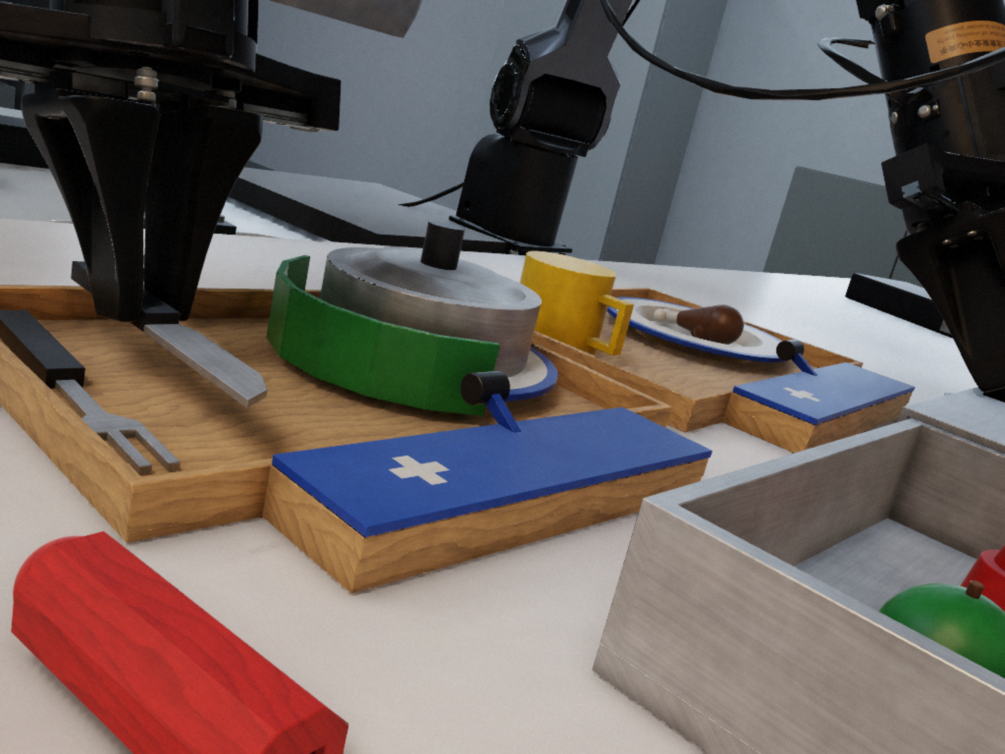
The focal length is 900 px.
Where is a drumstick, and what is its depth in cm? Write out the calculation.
Location: (705, 324)
Opposite edges: (655, 310), (743, 328)
Span in pixels = sqrt((743 - 655)^2 + (328 - 310)^2) = 90 px
Actual span: about 6.0 cm
Depth = focal length * actual span / span in pixels = 900 * 6.0 / 90 = 60.0 cm
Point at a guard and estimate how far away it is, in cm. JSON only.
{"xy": [405, 363], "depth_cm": 33.3}
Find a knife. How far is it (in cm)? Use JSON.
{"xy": [209, 360], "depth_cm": 27.9}
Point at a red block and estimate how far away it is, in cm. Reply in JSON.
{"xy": [133, 617], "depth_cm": 15.7}
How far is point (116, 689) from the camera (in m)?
0.151
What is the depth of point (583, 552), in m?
0.274
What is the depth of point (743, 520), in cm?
23.5
